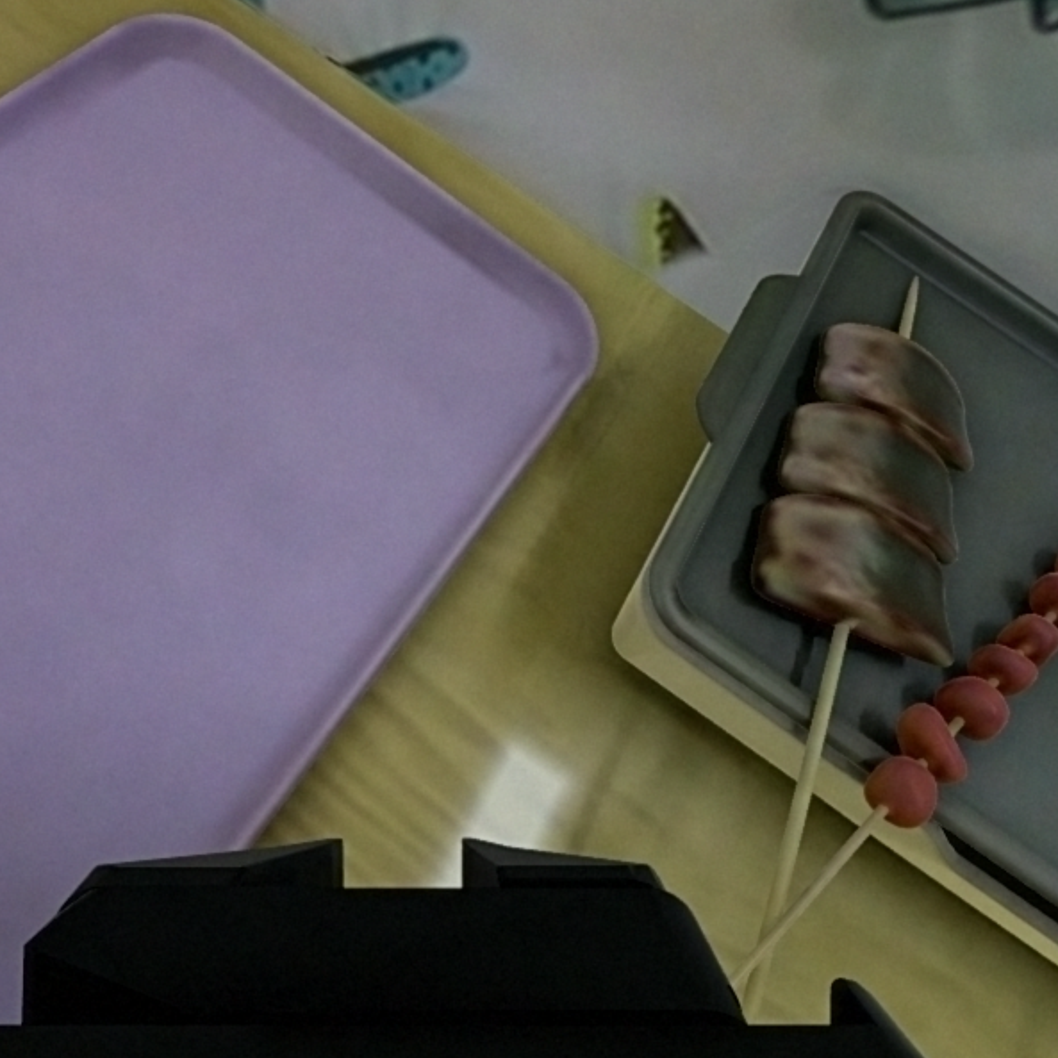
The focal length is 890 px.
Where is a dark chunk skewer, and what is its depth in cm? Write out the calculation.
Position in the image: (884, 452)
Opposite edges: (776, 604), (947, 621)
Size in pixels = sqrt((947 - 776)^2 + (621 - 604)^2) = 172 px
Physical size: about 4.6 cm
Depth = focal length * physical size / size in pixels = 890 * 4.6 / 172 = 23.8 cm
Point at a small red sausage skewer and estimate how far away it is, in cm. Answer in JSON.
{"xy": [980, 718], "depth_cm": 22.7}
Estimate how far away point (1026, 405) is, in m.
0.31
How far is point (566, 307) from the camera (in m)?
0.34
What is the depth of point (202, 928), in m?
0.09
